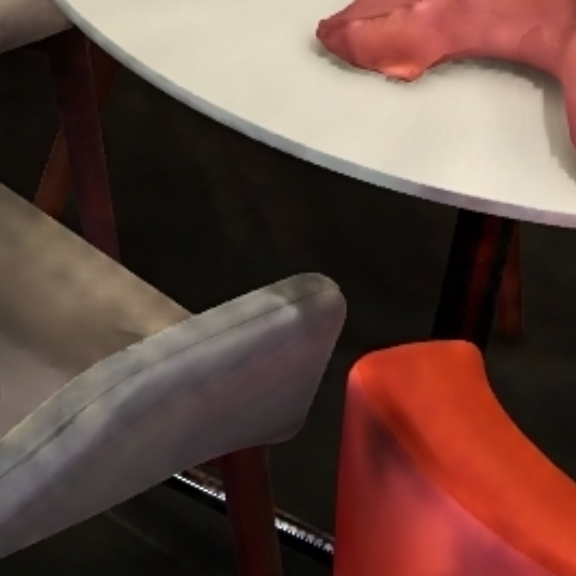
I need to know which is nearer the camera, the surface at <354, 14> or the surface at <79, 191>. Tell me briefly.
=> The surface at <354, 14>, I think.
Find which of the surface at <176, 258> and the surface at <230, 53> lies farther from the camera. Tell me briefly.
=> The more distant is the surface at <176, 258>.
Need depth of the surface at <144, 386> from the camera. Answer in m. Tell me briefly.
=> I'd estimate 3.07 metres.
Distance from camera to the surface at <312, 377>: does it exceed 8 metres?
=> no
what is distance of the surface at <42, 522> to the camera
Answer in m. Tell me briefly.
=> Looks like 3.15 metres.
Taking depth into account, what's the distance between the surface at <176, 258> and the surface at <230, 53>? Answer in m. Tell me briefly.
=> Looks like 1.20 metres.
